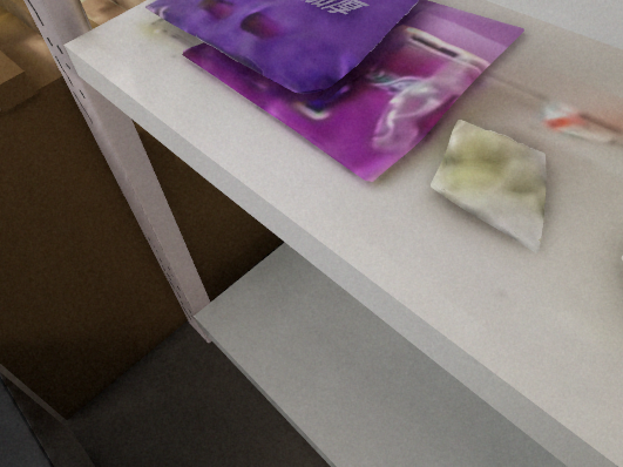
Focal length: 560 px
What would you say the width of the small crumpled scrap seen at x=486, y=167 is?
Close to 5.7 centimetres.

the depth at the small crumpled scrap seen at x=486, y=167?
I'd estimate 30.2 centimetres.

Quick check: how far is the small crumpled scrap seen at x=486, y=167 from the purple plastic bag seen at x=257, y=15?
My estimate is 18.4 centimetres.

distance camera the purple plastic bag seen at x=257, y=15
Its depth is about 38.0 centimetres.

